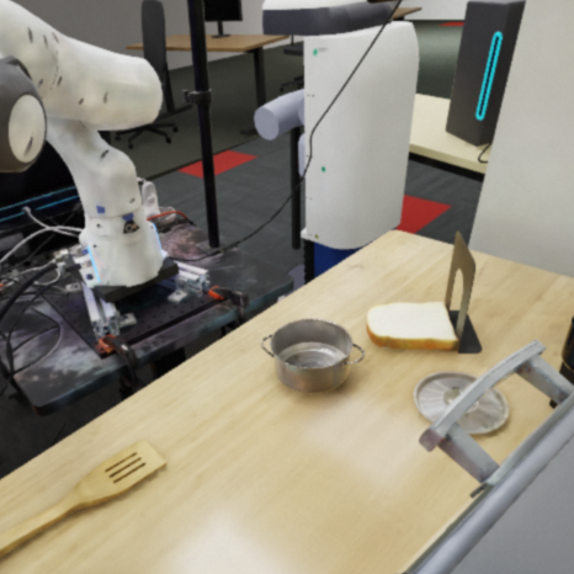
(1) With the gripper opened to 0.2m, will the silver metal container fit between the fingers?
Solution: Yes.
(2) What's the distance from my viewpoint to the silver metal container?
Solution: It's 0.754m away.
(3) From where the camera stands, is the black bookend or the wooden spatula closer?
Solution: The wooden spatula, it seems.
